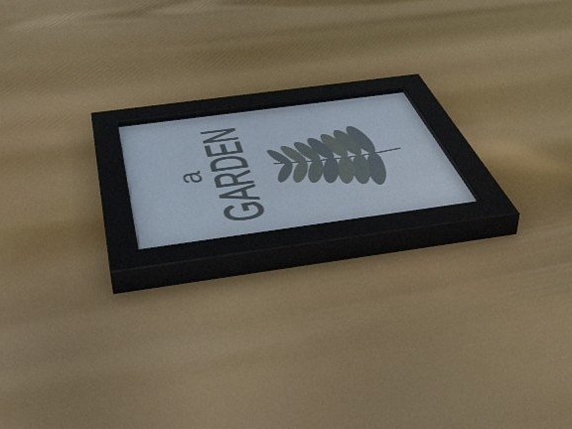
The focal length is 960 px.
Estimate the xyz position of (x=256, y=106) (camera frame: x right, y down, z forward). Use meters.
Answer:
(-0.017, -0.064, 0.571)

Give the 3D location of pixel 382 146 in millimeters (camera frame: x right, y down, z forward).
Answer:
(54, -38, 538)

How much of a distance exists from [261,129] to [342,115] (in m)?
0.049

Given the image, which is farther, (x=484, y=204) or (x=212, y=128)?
(x=212, y=128)

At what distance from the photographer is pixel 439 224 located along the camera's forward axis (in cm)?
47.2

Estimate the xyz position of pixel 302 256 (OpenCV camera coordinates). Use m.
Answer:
(0.008, 0.020, 0.464)

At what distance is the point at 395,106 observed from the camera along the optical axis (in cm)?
57.4

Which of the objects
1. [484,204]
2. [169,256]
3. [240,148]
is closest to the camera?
[169,256]

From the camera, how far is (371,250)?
472 millimetres

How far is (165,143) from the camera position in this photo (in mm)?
543

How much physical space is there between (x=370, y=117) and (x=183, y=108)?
0.111 meters

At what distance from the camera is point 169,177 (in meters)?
0.515

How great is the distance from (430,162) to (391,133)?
0.036 metres

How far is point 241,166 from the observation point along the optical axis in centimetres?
52.3

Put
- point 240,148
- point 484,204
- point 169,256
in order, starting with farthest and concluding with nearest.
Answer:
1. point 240,148
2. point 484,204
3. point 169,256

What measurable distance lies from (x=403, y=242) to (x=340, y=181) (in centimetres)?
5.6

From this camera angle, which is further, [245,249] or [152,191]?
[152,191]

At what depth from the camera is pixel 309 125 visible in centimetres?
55.7

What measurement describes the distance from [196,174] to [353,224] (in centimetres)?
9.7

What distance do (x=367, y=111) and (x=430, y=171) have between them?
0.232 ft

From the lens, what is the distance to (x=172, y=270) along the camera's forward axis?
0.452 m

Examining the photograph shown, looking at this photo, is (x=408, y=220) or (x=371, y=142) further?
(x=371, y=142)

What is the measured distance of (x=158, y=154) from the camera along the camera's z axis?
0.534 metres
